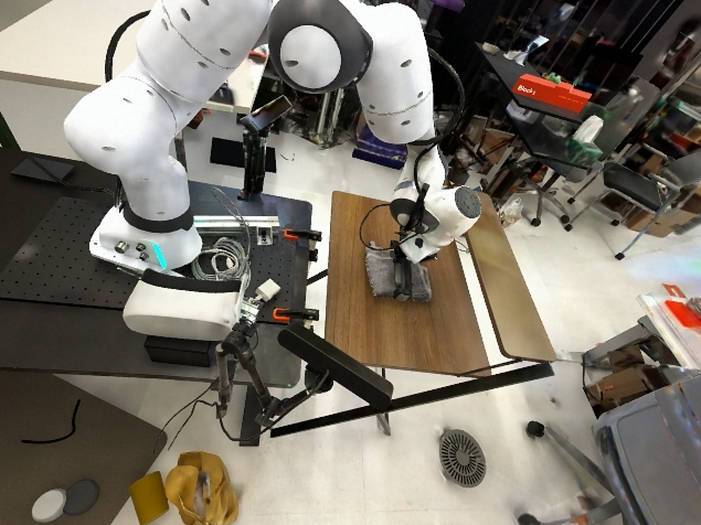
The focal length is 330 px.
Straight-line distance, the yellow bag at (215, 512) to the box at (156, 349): 0.649 meters.
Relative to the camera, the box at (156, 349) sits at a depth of 0.625 meters.
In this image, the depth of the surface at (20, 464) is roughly 1.045 meters.
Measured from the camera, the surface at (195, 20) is 0.386 meters away.
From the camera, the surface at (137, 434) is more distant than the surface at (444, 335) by 0.261 meters.
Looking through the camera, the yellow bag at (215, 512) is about 0.958 meters away.
